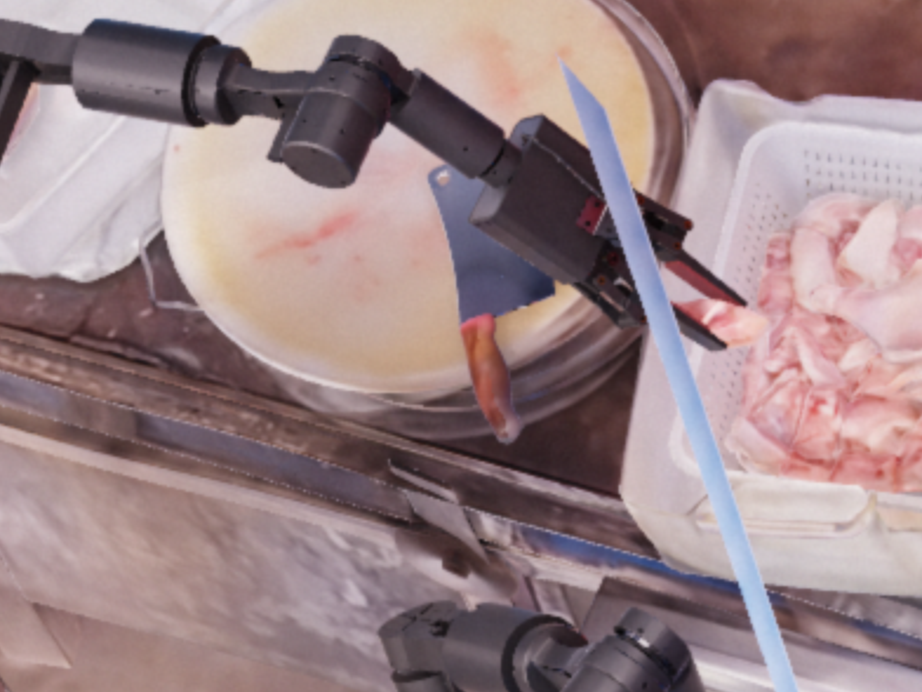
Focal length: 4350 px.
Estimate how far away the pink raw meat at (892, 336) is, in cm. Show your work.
True size ≈ 6.6 cm
Edge pixels: (880, 287), (899, 364)
Size in pixels = √((899 − 880)² + (364 − 287)²) = 79 px
Distance from the camera = focal length × true size / size in pixels = 4350 × 6.6 / 79 = 363.4 cm
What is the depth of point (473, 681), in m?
3.241
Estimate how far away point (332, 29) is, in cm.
369.5
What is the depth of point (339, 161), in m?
3.199
